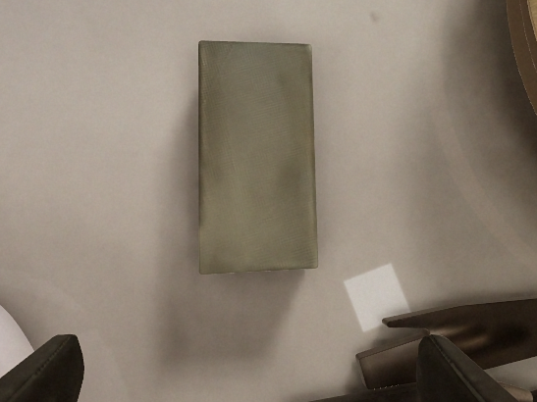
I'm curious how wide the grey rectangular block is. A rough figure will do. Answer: 2 in
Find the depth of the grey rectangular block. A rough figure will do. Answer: 7 in
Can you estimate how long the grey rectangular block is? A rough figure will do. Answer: 4 in
